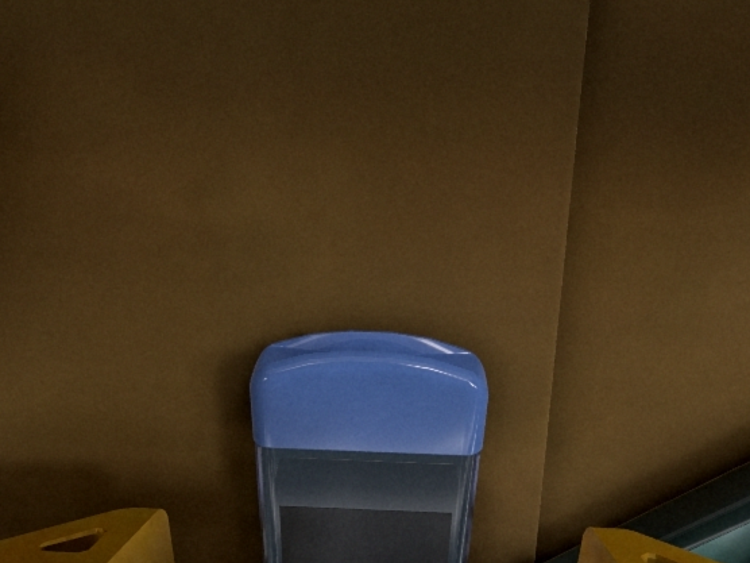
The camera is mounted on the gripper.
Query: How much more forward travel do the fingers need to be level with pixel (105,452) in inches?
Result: Approx. 0.6 inches
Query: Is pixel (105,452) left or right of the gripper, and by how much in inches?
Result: Left by 1.6 inches
